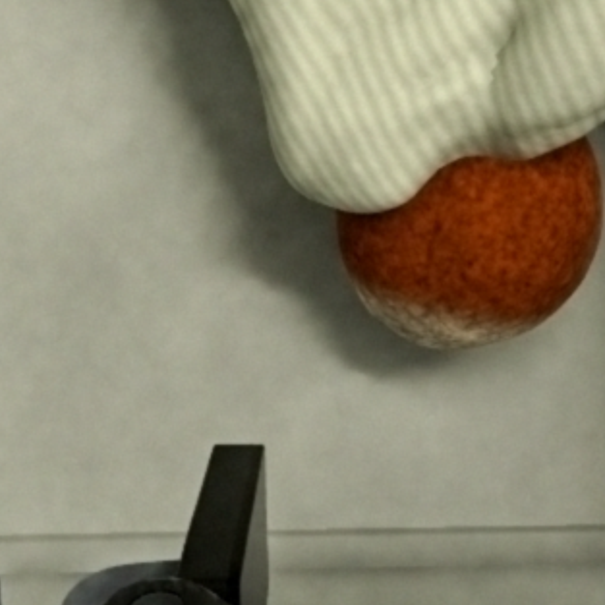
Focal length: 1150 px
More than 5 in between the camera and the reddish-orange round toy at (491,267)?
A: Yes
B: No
A
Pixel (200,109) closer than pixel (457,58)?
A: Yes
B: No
B
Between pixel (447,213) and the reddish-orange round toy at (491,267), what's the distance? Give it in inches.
0.7 in
